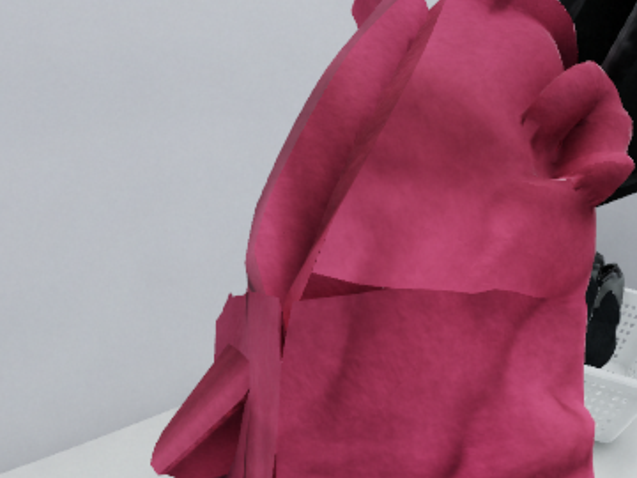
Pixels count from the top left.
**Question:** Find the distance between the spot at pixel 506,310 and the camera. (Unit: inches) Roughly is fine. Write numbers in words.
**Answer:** Three inches.

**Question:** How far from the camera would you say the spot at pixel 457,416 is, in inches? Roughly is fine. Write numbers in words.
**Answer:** Three inches.

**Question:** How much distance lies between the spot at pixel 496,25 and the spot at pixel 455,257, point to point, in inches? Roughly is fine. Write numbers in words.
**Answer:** Two inches.

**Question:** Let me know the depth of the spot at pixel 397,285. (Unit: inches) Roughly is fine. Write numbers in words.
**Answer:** Three inches.

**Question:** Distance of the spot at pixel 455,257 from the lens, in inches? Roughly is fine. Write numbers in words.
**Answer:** Three inches.

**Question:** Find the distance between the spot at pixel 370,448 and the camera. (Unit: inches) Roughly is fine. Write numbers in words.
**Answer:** Three inches.

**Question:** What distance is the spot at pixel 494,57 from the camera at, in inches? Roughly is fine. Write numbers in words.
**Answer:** Four inches.

